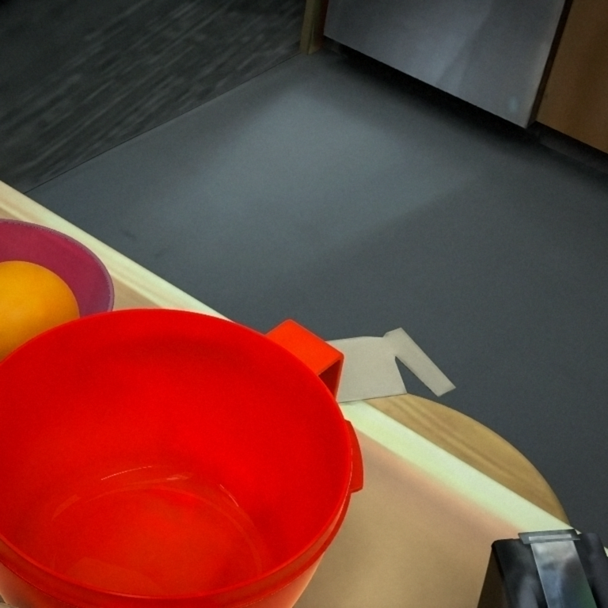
### which is deeper the spot at 356,455 or the flat strip @ 376,373
Answer in a sentence.
The flat strip @ 376,373 is further.

### Need depth of the spot at 256,248 from the camera. Report lengths in centimetres. Tell me briefly.
Maybe 227.3 cm.

### Work out how far the spot at 229,496 is from the camera's viewpoint. Report lengths in centimetres. Tell me briefly.
Estimated at 47.0 cm.

